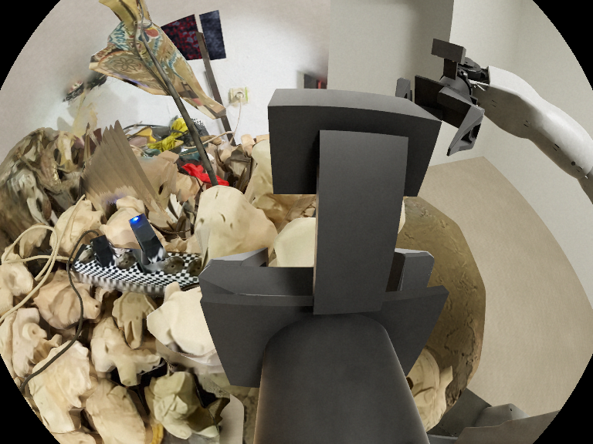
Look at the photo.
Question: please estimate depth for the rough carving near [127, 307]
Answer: Roughly 0.256 m.

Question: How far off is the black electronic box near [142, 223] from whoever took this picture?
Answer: Somewhere near 0.267 m.

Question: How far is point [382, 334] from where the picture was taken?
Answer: I'd say 0.073 m.

